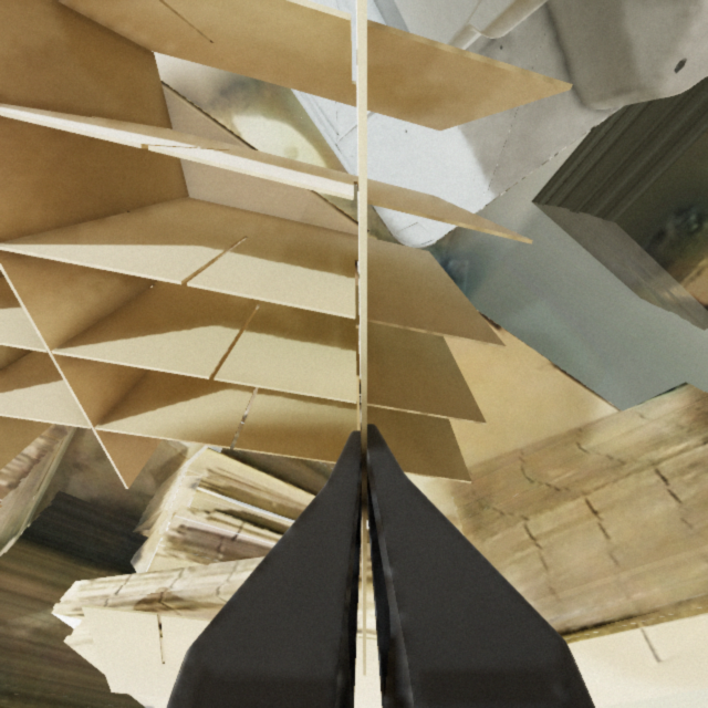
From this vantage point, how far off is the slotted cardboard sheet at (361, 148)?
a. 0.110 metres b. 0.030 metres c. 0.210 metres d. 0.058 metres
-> d.
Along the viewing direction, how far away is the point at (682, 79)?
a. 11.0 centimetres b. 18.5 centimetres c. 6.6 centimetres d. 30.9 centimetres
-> d.
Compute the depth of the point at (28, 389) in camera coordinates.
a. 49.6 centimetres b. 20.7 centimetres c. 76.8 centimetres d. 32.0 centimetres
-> b.
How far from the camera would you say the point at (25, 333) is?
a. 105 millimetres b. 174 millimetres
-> b.
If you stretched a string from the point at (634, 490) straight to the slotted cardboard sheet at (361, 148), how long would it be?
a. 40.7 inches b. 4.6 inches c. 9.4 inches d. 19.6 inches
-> d.
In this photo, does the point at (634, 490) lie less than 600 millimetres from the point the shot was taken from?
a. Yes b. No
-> a.
